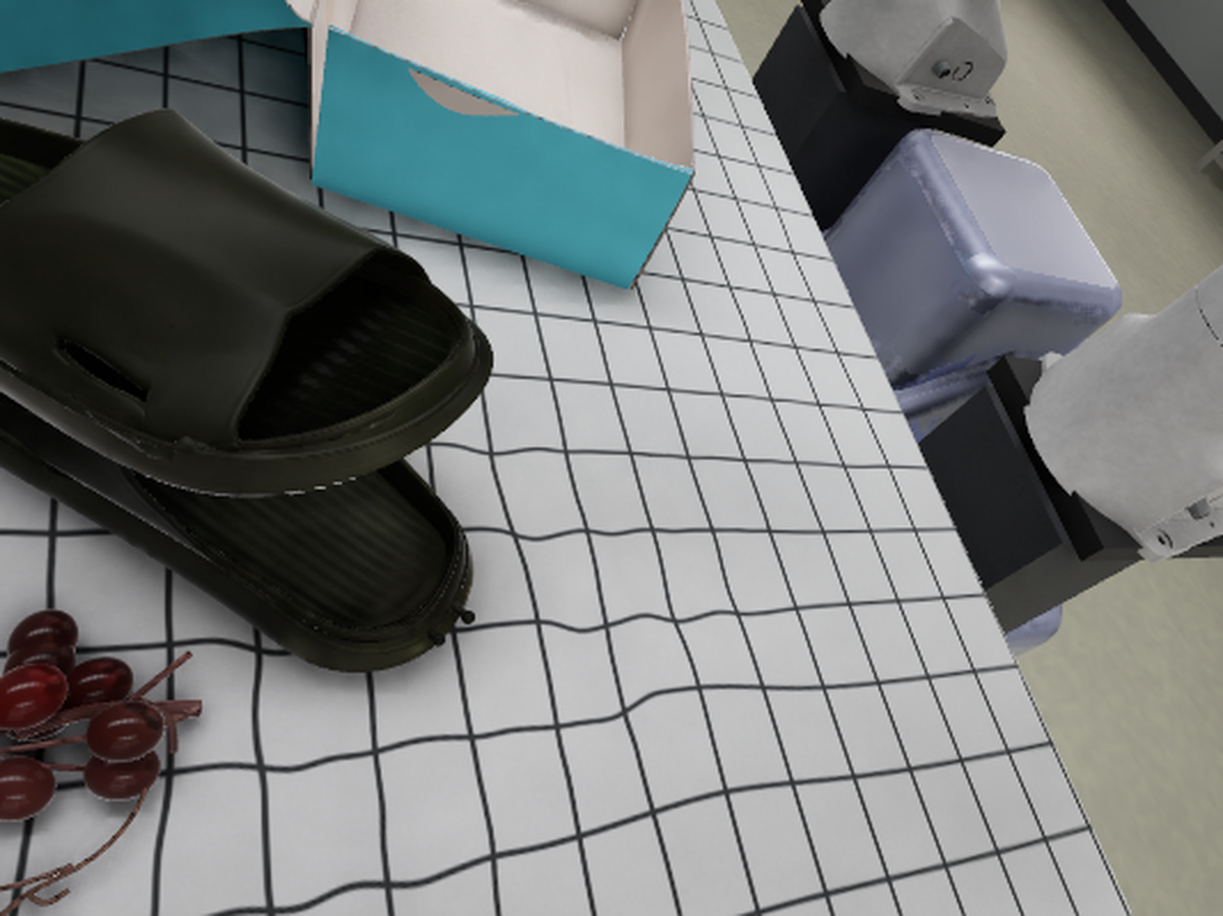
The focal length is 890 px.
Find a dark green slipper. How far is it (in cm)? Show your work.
Pixel: (102, 262)
Edge pixels: (95, 449), (264, 176)
Size in pixels = √((264 - 95)² + (449 - 176)²) = 321 px
Physical size ≈ 10.7 cm
Distance = focal length × physical size / size in pixels = 890 × 10.7 / 321 = 29.7 cm
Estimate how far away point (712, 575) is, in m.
0.47
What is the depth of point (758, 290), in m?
0.63
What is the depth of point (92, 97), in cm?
45.8
